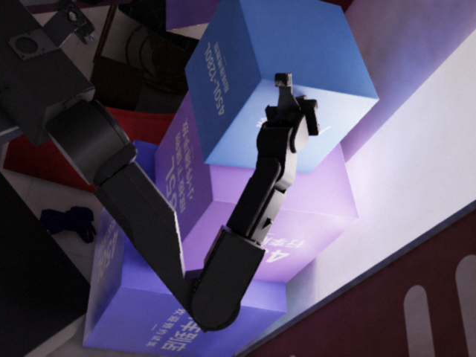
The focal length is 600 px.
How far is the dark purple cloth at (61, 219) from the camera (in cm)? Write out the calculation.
Actual size ≈ 19.6 cm
Edge pixels: (41, 214), (93, 227)
Apparent size = √((93 - 41)² + (227 - 214)²) = 54 px
Distance from the camera = focal length · actual size / apparent size = 600 · 19.6 / 54 = 217.8 cm
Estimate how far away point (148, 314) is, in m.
1.75
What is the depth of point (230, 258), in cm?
105.2
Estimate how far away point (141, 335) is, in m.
1.88
